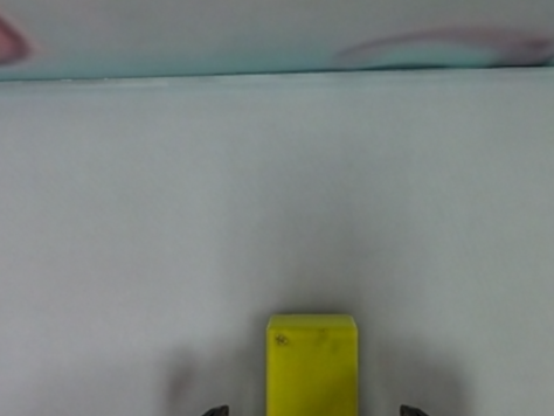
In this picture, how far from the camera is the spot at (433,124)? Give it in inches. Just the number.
4.9

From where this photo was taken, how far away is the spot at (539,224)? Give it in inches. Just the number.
4.8

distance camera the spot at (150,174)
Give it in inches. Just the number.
5.4

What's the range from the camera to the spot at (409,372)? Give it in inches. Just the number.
5.1

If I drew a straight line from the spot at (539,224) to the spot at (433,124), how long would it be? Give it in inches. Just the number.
2.2

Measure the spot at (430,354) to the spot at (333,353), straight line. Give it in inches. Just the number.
1.6

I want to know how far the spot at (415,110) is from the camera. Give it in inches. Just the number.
5.0

